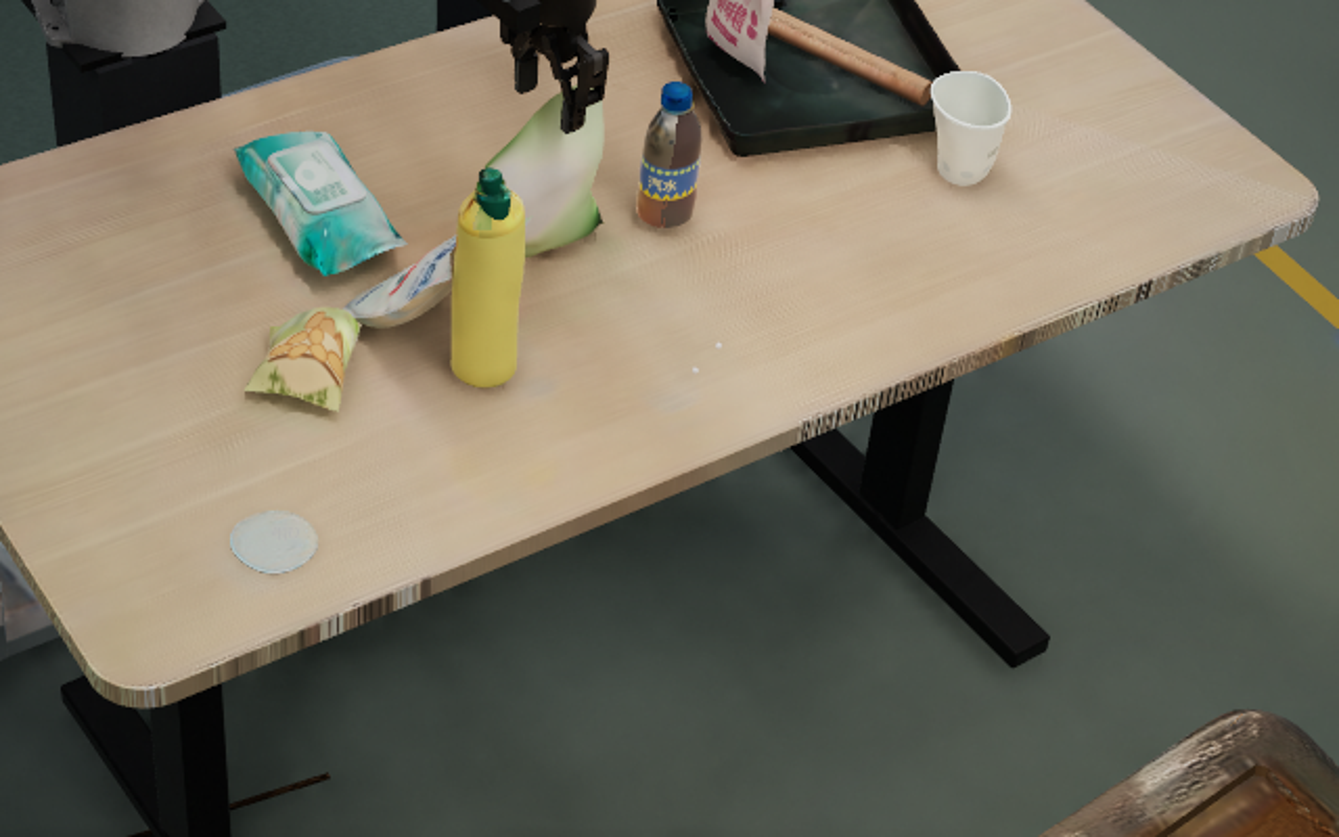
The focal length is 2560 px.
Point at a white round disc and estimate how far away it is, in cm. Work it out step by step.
Location: (296, 538)
Edges: (230, 541), (317, 541)
Apparent span = 317 - 230 = 87 px
Real span ≈ 7.5 cm
Depth = focal length × real span / apparent span = 2560 × 7.5 / 87 = 220.7 cm
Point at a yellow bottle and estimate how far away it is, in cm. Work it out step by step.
Location: (498, 275)
Edges: (452, 282), (520, 288)
Apparent span = √((520 - 452)² + (288 - 282)²) = 68 px
Real span ≈ 6.2 cm
Depth = focal length × real span / apparent span = 2560 × 6.2 / 68 = 233.4 cm
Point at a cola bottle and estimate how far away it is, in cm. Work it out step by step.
Location: (657, 208)
Edges: (640, 160), (698, 168)
Apparent span = √((698 - 640)² + (168 - 160)²) = 59 px
Real span ≈ 5.8 cm
Depth = focal length × real span / apparent span = 2560 × 5.8 / 59 = 251.7 cm
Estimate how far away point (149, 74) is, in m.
2.74
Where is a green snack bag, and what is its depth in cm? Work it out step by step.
Location: (304, 367)
Edges: (270, 343), (347, 364)
Apparent span = √((347 - 270)² + (364 - 343)²) = 80 px
Real span ≈ 7.7 cm
Depth = focal length × real span / apparent span = 2560 × 7.7 / 80 = 246.4 cm
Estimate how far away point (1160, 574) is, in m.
3.30
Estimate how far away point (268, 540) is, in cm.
223.1
